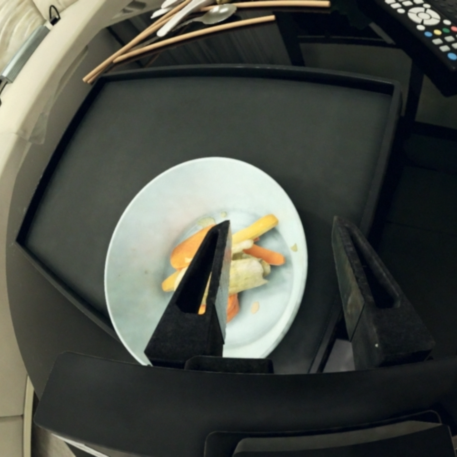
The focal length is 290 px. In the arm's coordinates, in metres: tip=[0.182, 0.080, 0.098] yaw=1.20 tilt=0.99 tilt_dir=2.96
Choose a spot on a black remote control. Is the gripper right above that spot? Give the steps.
Black remote control: at (452, 58)
Where the gripper would land: (295, 240)
Error right in the picture ≈ 0.133 m
Error up in the picture ≈ 0.135 m
Picture right, in the arm's axes = (cos(yaw), sin(yaw)) = (cos(1.20), sin(1.20)) = (0.362, 0.932)
Picture up, in the arm's axes = (-sin(yaw), cos(yaw)) = (-0.932, 0.362)
Move = error right * picture right + error up * picture up = 0.133 * (0.362, 0.932) + 0.135 * (-0.932, 0.362) = (-0.078, 0.173) m
Target = tip + move = (0.182, 0.080) + (-0.078, 0.173) = (0.104, 0.253) m
Distance to move = sqrt((-0.078)^2 + 0.173^2) = 0.190 m
Lined up (within 0.02 m)? 0.190 >= 0.02, so no
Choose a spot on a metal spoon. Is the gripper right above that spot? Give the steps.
Metal spoon: at (224, 13)
Where the gripper would land: (295, 240)
Error right in the picture ≈ -0.072 m
Error up in the picture ≈ 0.301 m
Picture right, in the arm's axes = (cos(yaw), sin(yaw)) = (cos(1.20), sin(1.20)) = (0.362, 0.932)
Picture up, in the arm's axes = (-sin(yaw), cos(yaw)) = (-0.932, 0.362)
Move = error right * picture right + error up * picture up = -0.072 * (0.362, 0.932) + 0.301 * (-0.932, 0.362) = (-0.307, 0.042) m
Target = tip + move = (0.182, 0.080) + (-0.307, 0.042) = (-0.125, 0.122) m
Distance to move = sqrt((-0.307)^2 + 0.042^2) = 0.310 m
Lined up (within 0.02 m)? 0.310 >= 0.02, so no
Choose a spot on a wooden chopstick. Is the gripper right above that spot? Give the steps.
Wooden chopstick: at (260, 4)
Where the gripper would land: (295, 240)
Error right in the picture ≈ -0.025 m
Error up in the picture ≈ 0.294 m
Picture right, in the arm's axes = (cos(yaw), sin(yaw)) = (cos(1.20), sin(1.20)) = (0.362, 0.932)
Picture up, in the arm's axes = (-sin(yaw), cos(yaw)) = (-0.932, 0.362)
Move = error right * picture right + error up * picture up = -0.025 * (0.362, 0.932) + 0.294 * (-0.932, 0.362) = (-0.283, 0.083) m
Target = tip + move = (0.182, 0.080) + (-0.283, 0.083) = (-0.101, 0.163) m
Distance to move = sqrt((-0.283)^2 + 0.083^2) = 0.295 m
Lined up (within 0.02 m)? 0.295 >= 0.02, so no
